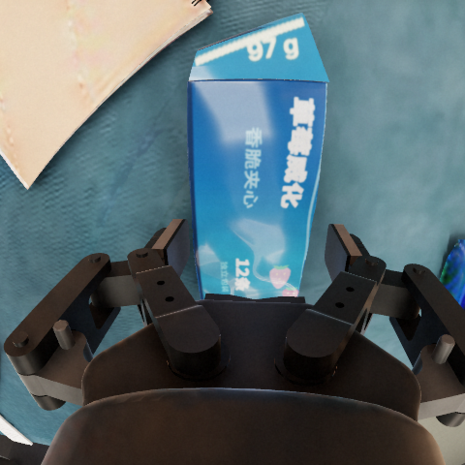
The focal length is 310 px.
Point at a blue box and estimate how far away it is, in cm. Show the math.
Position in the image: (261, 232)
Endpoints: (188, 156), (321, 156)
Size in the image = 321 - 188 = 133 px
Actual size ≈ 5.2 cm
Depth = focal length * actual size / size in the image = 310 * 5.2 / 133 = 12.1 cm
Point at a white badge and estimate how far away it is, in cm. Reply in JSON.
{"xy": [1, 424], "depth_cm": 29.8}
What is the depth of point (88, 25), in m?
0.119
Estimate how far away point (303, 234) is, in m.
0.135
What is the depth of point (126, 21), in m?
0.121
